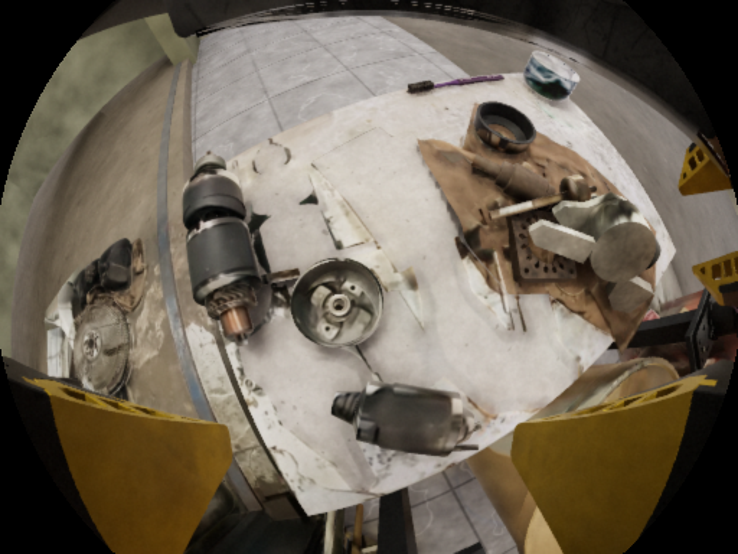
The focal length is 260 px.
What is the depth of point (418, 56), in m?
1.015
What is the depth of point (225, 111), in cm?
98.6
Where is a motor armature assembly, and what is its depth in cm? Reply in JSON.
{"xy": [212, 270], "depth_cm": 16.5}
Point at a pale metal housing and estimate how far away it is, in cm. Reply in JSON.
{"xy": [607, 243], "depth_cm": 15.0}
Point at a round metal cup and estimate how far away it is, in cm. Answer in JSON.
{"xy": [349, 297], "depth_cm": 21.4}
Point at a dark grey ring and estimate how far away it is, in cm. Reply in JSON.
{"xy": [519, 129], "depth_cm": 25.3}
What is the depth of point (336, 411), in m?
0.162
